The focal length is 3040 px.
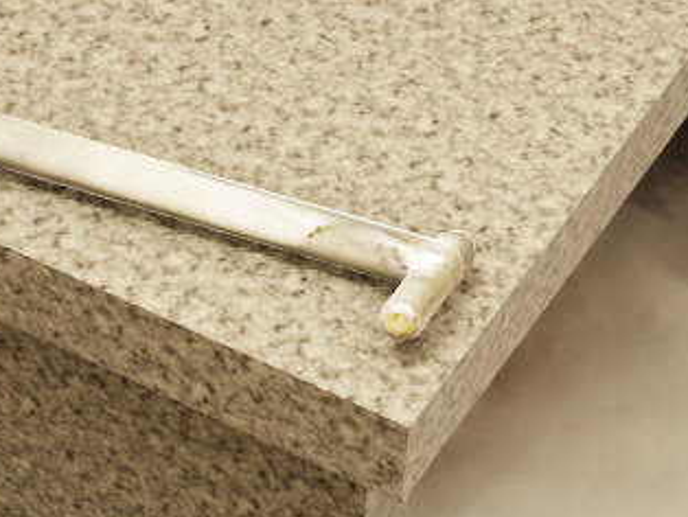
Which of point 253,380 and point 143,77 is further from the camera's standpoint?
point 143,77

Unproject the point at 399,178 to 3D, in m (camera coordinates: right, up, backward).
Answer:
(0.013, 0.019, -0.718)

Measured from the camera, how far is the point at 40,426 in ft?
2.54

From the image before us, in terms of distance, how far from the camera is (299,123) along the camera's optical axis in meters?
0.73

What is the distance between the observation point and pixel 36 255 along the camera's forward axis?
69.2 centimetres

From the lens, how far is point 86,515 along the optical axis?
788 millimetres

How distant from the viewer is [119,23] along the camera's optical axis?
2.469 feet

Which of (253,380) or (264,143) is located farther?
(264,143)

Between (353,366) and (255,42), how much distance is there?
112mm

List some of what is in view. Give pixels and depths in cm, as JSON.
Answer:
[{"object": "bar", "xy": [336, 233], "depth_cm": 68.7}]

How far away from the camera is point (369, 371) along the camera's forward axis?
0.67m

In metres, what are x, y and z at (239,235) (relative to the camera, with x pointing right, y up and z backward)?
(-0.024, 0.005, -0.696)

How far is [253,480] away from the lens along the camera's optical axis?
0.74 meters

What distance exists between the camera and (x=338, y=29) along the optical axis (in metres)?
0.76

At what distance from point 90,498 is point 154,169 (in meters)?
0.12

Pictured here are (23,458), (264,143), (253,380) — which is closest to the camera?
(253,380)

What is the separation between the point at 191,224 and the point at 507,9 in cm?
11.3

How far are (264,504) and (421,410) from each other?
0.09 meters
